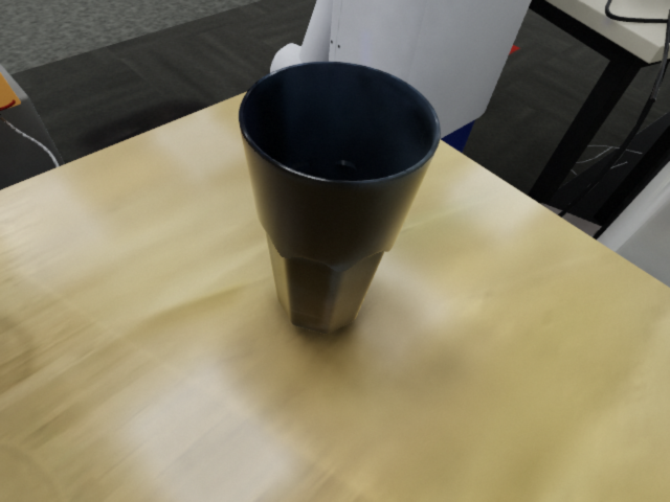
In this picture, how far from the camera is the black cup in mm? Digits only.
138
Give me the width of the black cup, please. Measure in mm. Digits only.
67
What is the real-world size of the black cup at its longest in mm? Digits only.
109
